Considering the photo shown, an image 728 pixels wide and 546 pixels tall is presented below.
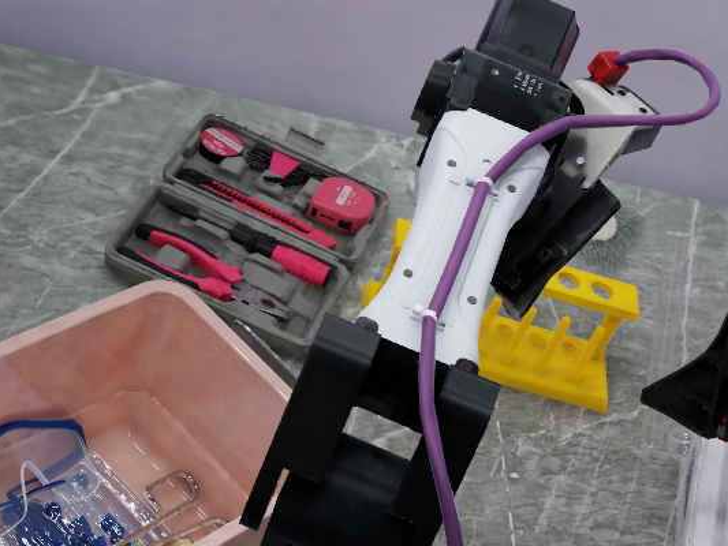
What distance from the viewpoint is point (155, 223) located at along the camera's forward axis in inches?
58.98

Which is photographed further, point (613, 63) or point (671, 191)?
point (671, 191)

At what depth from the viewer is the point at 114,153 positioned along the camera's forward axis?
5.119ft

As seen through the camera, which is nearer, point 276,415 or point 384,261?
point 276,415

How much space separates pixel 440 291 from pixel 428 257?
0.031 m

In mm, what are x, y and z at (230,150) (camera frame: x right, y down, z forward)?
(-128, -117, 1587)

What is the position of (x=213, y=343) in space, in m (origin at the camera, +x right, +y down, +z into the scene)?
(-0.111, 0.052, 1.225)

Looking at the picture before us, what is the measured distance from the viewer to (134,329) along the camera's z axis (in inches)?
48.89

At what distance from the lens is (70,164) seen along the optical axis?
1530 millimetres

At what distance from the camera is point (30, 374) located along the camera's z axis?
3.862 feet

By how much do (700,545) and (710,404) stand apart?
0.553 ft

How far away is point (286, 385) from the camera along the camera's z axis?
3.933ft

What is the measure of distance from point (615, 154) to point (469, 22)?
591 millimetres

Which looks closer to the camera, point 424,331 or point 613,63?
point 424,331

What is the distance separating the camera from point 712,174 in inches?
70.15

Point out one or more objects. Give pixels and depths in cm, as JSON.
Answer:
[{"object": "clear test tube", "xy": [660, 335], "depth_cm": 133.0}, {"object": "wire gauze", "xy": [600, 235], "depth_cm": 168.9}, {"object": "yellow test tube rack", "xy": [516, 358], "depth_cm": 150.2}, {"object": "pliers", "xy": [224, 287], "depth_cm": 143.8}]

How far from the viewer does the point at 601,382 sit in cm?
151.3

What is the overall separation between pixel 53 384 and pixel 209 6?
535 mm
